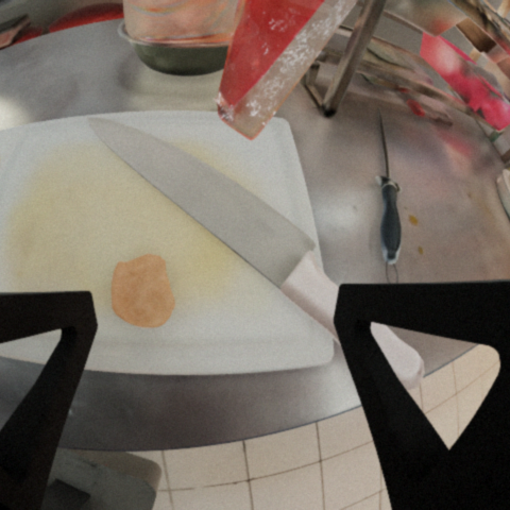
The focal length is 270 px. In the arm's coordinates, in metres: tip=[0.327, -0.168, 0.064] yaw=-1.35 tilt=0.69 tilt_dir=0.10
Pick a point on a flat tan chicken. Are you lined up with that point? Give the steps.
Flat tan chicken: pixel (146, 289)
Going straight down, the gripper lands at: (201, 338)
Offset right in the picture: about -0.036 m
Offset up in the picture: about 0.028 m
Picture right, in the arm's axes = (cos(yaw), sin(yaw)) = (cos(-1.35), sin(-1.35)) = (0.219, -0.976)
Picture up, in the arm's axes = (-sin(yaw), cos(yaw)) = (0.976, 0.219)
Move = offset right * picture right + offset up * picture up = -0.036 * (0.219, -0.976) + 0.028 * (0.976, 0.219) = (0.019, 0.041) m
Target = tip + move = (0.327, -0.168) + (0.019, 0.041) = (0.346, -0.127) m
Distance to move = sqrt(0.019^2 + 0.041^2) = 0.045 m
Lined up (within 0.02 m)? 0.045 >= 0.02, so no
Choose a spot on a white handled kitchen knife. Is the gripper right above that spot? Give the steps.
White handled kitchen knife: pixel (304, 286)
Going straight down, the gripper lands at: (201, 338)
Offset right in the picture: about 0.068 m
Offset up in the picture: about 0.033 m
Picture right, in the arm's axes = (cos(yaw), sin(yaw)) = (cos(-1.35), sin(-1.35)) = (0.219, -0.976)
Picture up, in the arm's axes = (-sin(yaw), cos(yaw)) = (0.976, 0.219)
Move = offset right * picture right + offset up * picture up = 0.068 * (0.219, -0.976) + 0.033 * (0.976, 0.219) = (0.047, -0.059) m
Target = tip + move = (0.327, -0.168) + (0.047, -0.059) = (0.374, -0.227) m
Distance to move = sqrt(0.047^2 + (-0.059)^2) = 0.075 m
Lined up (within 0.02 m)? 0.075 >= 0.02, so no
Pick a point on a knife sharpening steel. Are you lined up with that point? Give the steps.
Knife sharpening steel: pixel (393, 233)
Going straight down, the gripper lands at: (201, 338)
Offset right in the picture: about 0.169 m
Offset up in the picture: about 0.084 m
Picture right, in the arm's axes = (cos(yaw), sin(yaw)) = (cos(-1.35), sin(-1.35)) = (0.219, -0.976)
Picture up, in the arm's axes = (-sin(yaw), cos(yaw)) = (0.976, 0.219)
Move = offset right * picture right + offset up * picture up = 0.169 * (0.219, -0.976) + 0.084 * (0.976, 0.219) = (0.119, -0.147) m
Target = tip + move = (0.327, -0.168) + (0.119, -0.147) = (0.446, -0.315) m
Distance to move = sqrt(0.119^2 + (-0.147)^2) = 0.189 m
Lined up (within 0.02 m)? 0.189 >= 0.02, so no
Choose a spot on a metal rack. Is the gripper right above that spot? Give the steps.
Metal rack: pixel (370, 13)
Going straight down, the gripper lands at: (201, 338)
Offset right in the picture: about 0.145 m
Offset up in the picture: about 0.259 m
Picture right, in the arm's axes = (cos(yaw), sin(yaw)) = (cos(-1.35), sin(-1.35)) = (0.219, -0.976)
Picture up, in the arm's axes = (-sin(yaw), cos(yaw)) = (0.976, 0.219)
Move = offset right * picture right + offset up * picture up = 0.145 * (0.219, -0.976) + 0.259 * (0.976, 0.219) = (0.285, -0.085) m
Target = tip + move = (0.327, -0.168) + (0.285, -0.085) = (0.612, -0.253) m
Distance to move = sqrt(0.285^2 + (-0.085)^2) = 0.297 m
Lined up (within 0.02 m)? 0.297 >= 0.02, so no
